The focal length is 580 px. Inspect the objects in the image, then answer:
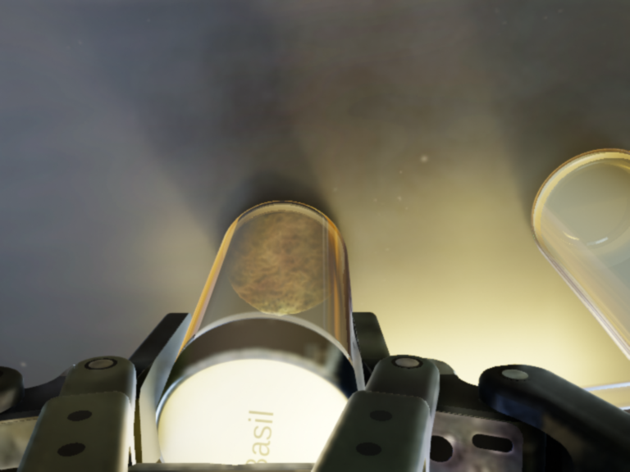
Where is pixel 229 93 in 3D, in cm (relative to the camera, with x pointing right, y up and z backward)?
(-2.7, 4.5, -18.1)

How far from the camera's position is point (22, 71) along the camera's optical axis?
0.587 feet

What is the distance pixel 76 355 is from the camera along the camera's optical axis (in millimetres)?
222

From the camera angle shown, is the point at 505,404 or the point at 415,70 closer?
the point at 505,404

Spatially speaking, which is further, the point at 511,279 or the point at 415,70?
the point at 511,279

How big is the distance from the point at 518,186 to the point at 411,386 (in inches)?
4.63

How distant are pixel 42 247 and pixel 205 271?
5.8 cm

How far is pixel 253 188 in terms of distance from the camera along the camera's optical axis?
194 mm

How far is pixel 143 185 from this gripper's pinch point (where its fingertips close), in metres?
0.08

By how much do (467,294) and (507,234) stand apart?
26mm

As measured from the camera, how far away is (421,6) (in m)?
0.17

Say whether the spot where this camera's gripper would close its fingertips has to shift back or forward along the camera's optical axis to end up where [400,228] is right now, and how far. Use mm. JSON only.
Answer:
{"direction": "forward", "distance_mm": 45}

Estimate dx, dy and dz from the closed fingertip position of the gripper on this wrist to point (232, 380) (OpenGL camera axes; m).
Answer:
(-0.005, 0.002, 0.042)

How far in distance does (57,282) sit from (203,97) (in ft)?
0.29

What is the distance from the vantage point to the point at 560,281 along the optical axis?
8.17 inches

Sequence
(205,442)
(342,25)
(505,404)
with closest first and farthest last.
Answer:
(505,404), (205,442), (342,25)

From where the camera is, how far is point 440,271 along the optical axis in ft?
0.68

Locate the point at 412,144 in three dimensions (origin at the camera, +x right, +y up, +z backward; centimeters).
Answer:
(3.2, 3.0, -18.8)

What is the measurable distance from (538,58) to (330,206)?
0.08 metres

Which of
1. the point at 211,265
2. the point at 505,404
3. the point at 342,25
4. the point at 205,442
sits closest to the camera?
the point at 505,404

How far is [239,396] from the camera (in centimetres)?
11.4

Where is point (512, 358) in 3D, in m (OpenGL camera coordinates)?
(0.076, -0.047, -0.221)

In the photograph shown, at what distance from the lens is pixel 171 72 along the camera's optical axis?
17.9cm

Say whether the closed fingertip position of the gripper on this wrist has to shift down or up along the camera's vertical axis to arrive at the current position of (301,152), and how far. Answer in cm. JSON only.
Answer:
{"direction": "up", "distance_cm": 5.7}

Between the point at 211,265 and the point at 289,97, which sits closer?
the point at 289,97

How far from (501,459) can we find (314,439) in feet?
0.12

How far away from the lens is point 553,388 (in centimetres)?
9.5
